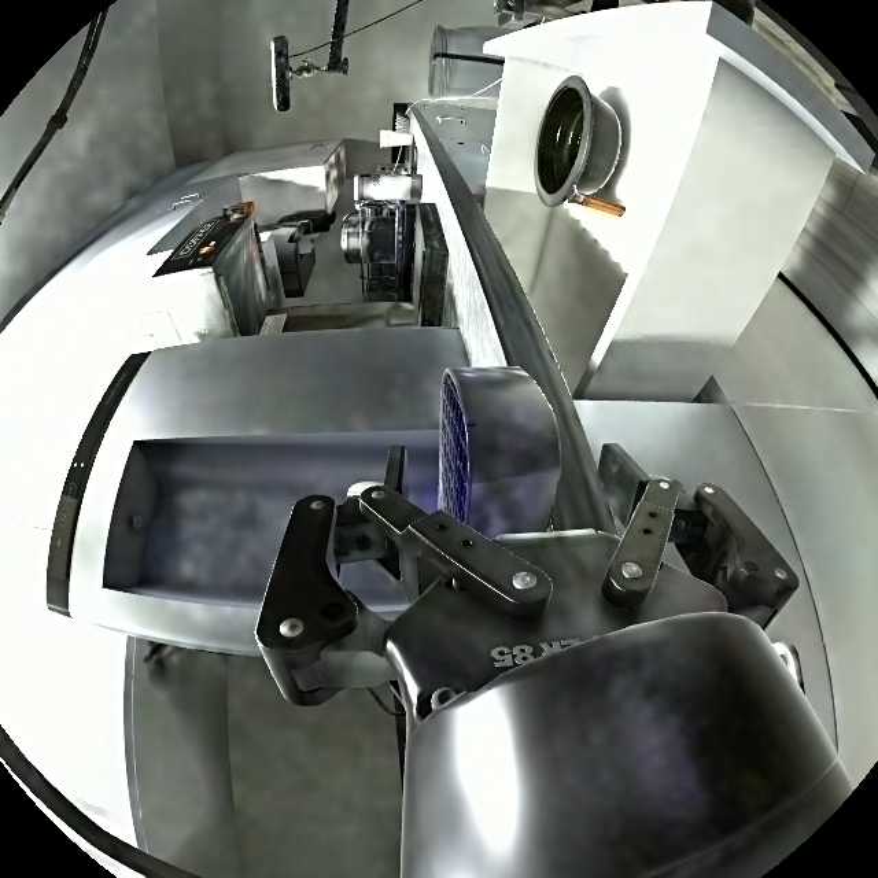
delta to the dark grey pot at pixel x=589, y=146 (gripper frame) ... 128 millimeters to the right, then 235 millimeters up, then 222 millimeters forward
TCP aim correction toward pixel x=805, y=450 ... 327 millimeters to the right, then 33 millimeters down
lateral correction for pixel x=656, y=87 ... 199 millimeters to the right
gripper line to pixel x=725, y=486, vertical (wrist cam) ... 40 millimeters down
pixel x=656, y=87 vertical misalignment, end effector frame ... 319 millimeters up
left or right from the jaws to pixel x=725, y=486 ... Right
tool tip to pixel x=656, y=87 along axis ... 189 millimeters
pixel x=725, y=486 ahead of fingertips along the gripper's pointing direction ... 17 millimeters
